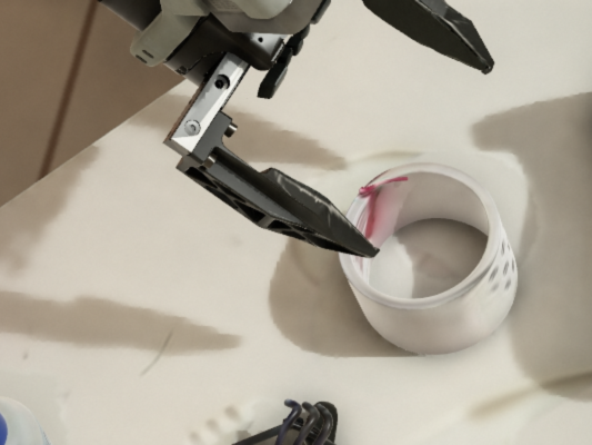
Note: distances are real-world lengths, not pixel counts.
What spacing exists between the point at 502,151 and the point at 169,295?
14.6 cm

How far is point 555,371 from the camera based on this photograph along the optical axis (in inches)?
33.44

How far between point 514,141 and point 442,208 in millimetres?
44

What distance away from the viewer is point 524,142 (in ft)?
2.949

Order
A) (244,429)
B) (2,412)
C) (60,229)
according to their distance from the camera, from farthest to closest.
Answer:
(60,229)
(244,429)
(2,412)

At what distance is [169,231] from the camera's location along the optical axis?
90.9 centimetres

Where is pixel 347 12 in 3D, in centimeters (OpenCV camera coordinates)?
(2.2, -8.9, 94.4)

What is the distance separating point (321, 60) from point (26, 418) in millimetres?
226

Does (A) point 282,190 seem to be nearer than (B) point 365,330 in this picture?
Yes

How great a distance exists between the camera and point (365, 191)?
86.0 cm

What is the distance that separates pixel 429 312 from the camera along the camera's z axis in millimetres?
834

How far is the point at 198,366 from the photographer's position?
877 millimetres

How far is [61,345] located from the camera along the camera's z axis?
0.893 m

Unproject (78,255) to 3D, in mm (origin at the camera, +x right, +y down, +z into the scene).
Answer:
(-89, 13, 911)

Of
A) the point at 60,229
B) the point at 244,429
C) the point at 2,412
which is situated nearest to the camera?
the point at 2,412

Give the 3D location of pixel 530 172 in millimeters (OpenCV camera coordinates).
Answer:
(94, -20, 892)

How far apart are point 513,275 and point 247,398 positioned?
11.4 cm

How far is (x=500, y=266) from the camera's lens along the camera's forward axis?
845mm

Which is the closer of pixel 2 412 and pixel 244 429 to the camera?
pixel 2 412

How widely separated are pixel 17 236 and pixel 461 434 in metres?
0.207

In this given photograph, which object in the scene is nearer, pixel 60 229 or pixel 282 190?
pixel 282 190

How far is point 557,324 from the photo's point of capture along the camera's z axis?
2.817 ft

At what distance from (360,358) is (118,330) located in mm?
100
